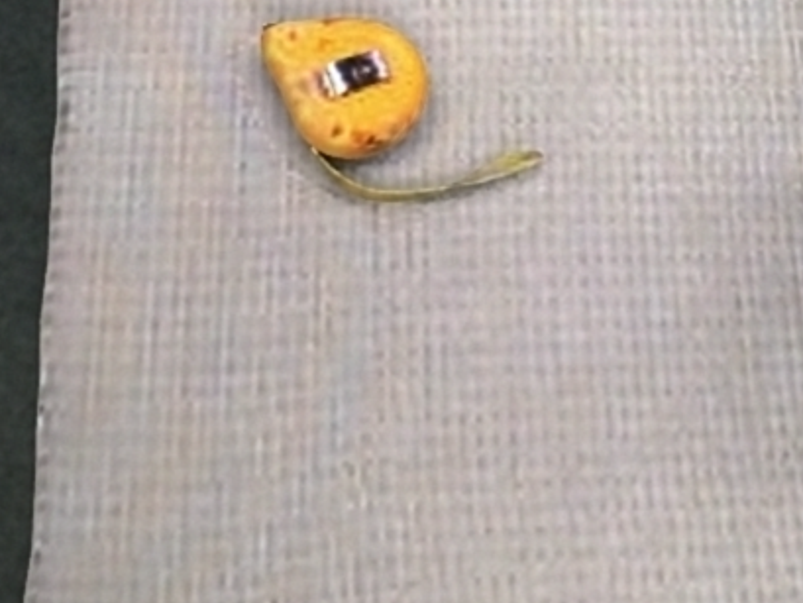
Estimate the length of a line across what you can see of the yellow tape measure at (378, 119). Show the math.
Real size ≈ 7.6 cm
Endpoints: (331, 176), (423, 67)
Size in the image = √((423 - 331)² + (176 - 67)²) = 143 px
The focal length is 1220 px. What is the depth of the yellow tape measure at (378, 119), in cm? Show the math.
Distance = focal length · real size / size in the image = 1220 · 7.6 / 143 = 64.8 cm
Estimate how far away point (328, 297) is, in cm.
63.8
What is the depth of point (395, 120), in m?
0.638
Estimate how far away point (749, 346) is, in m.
0.648
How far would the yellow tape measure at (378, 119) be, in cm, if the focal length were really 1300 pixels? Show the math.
Distance = focal length · real size / size in the image = 1300 · 7.6 / 143 = 69.1 cm
